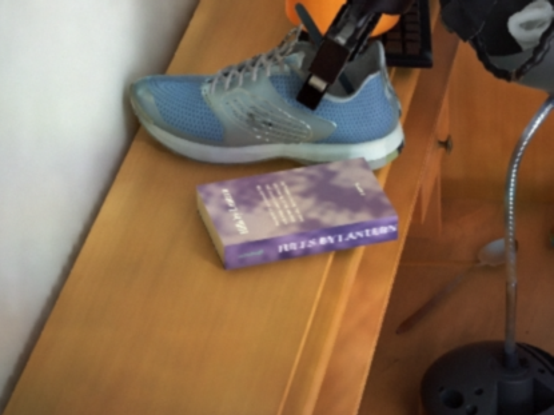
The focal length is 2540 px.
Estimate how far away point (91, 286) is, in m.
2.276
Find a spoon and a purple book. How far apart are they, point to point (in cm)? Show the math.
Spoon: at (497, 256), depth ≈ 304.0 cm
Purple book: at (303, 227), depth ≈ 229.2 cm
Offset across the image ≈ 26.2 cm
Depth offset = 304.0 - 229.2 = 74.8 cm
Distance = √(offset across the image² + depth offset²) = √(26.2² + 74.8²) = 79.3 cm
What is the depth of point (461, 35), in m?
2.256
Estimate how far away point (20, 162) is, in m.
2.167
